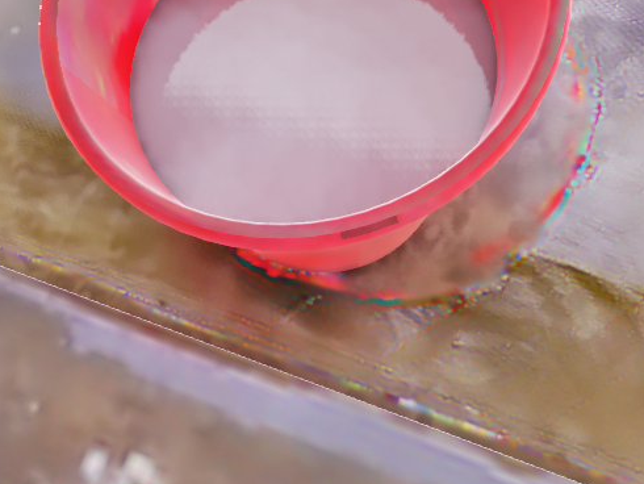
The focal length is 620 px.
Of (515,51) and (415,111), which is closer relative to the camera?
(515,51)

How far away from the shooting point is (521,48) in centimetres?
38.6

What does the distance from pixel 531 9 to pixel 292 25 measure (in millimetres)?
166

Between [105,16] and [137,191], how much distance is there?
0.534ft

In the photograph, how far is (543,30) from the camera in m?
0.344

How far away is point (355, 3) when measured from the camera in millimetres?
457

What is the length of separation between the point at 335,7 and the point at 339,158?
0.117 metres

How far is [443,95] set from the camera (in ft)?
1.416

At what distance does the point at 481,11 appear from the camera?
446 mm

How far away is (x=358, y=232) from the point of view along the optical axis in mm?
320

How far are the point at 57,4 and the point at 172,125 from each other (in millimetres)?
106

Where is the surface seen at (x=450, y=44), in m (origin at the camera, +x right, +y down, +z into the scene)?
(0.088, -0.136, 0.442)

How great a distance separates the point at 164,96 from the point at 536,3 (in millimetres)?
252

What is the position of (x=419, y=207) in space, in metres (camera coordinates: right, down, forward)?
(0.049, -0.017, 0.320)

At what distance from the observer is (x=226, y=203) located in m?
0.424

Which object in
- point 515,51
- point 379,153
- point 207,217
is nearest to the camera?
point 207,217

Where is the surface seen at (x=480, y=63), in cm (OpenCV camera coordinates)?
(10.7, -12.1, 43.6)

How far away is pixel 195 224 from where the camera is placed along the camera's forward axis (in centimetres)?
32.6

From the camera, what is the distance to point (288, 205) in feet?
1.376

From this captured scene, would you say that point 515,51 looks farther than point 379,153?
No

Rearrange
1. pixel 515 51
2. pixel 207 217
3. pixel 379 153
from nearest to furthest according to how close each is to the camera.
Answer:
pixel 207 217, pixel 515 51, pixel 379 153

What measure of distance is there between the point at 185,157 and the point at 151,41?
9.9 centimetres
